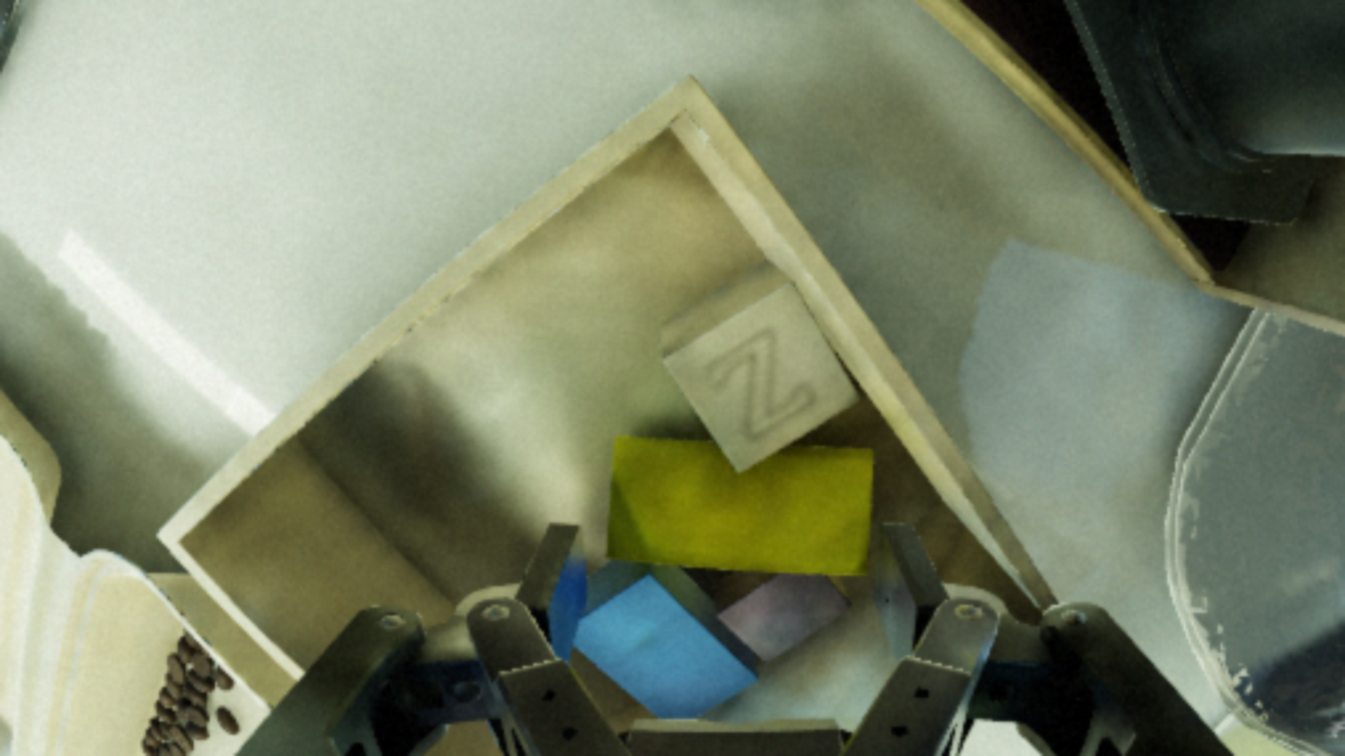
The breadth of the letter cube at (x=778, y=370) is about 1.2in.
